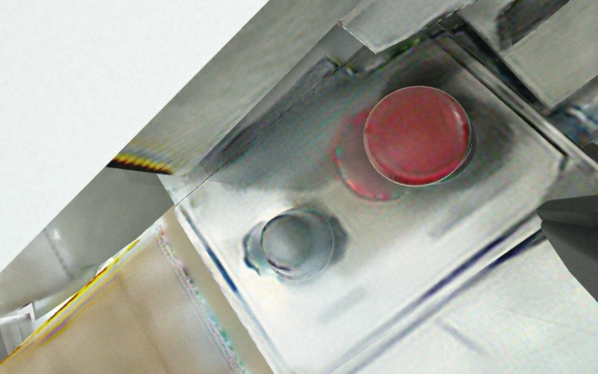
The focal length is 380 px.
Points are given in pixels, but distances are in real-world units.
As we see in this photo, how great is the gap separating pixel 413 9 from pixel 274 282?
0.414ft

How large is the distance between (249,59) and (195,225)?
0.279ft

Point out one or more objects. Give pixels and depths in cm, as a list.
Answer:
- grey knob (293, 247): 14.7 cm
- red push button (437, 132): 13.2 cm

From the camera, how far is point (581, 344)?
5.16 inches

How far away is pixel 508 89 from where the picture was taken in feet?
0.501

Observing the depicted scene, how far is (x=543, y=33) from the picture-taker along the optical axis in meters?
0.160

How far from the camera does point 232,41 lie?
119 millimetres

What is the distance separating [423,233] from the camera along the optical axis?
15.1cm

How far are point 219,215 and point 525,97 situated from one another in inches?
5.67

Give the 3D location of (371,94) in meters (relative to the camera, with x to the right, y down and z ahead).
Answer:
(0.032, -0.041, 0.167)

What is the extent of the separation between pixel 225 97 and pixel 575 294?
0.145 metres

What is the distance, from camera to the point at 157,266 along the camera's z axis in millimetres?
284

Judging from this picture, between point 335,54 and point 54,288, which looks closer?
point 335,54

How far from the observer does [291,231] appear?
5.82 inches

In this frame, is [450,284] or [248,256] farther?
[248,256]

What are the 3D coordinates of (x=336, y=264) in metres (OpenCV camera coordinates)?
(0.016, 0.032, 0.158)

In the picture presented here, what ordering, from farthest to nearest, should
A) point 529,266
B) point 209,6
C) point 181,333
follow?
point 181,333, point 529,266, point 209,6

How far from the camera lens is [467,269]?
14.4 centimetres
